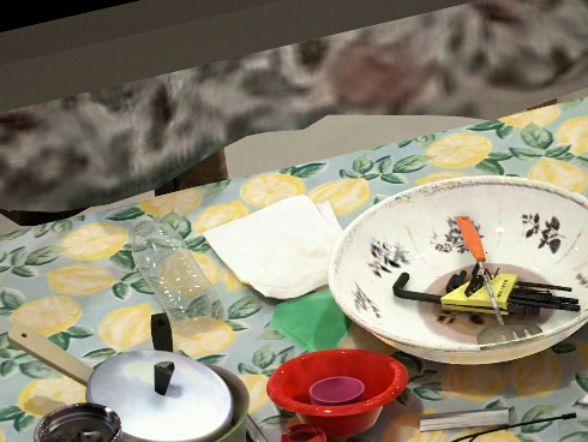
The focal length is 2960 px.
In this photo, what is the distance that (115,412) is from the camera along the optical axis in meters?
3.068

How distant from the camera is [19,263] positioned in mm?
3476

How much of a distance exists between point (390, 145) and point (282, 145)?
1439mm

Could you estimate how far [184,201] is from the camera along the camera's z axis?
354.9 cm

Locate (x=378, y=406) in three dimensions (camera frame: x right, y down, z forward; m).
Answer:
(0.088, 0.193, 3.075)

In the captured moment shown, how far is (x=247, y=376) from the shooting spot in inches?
127.80

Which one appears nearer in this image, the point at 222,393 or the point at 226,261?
the point at 222,393

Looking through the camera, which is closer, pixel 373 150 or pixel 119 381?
pixel 119 381

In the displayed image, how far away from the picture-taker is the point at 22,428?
3210 millimetres

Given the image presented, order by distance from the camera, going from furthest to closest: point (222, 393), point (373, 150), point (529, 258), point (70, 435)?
point (373, 150)
point (529, 258)
point (222, 393)
point (70, 435)

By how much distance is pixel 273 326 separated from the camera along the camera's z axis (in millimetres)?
3316

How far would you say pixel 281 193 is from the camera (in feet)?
11.617

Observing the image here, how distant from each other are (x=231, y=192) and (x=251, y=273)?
18.2 cm

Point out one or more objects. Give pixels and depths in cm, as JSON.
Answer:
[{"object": "white paper napkin", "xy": [281, 264], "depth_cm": 339.8}, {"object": "beige utensil handle", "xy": [16, 336], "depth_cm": 315.8}, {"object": "clear plastic water bottle", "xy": [161, 274], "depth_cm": 333.5}, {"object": "silver-grey rectangular bar", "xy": [427, 422], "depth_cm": 314.2}]

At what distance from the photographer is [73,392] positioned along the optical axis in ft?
10.680

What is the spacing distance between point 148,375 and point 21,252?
0.424m

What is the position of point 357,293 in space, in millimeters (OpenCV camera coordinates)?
(70, 81, 3294)

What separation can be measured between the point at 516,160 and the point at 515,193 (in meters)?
0.169
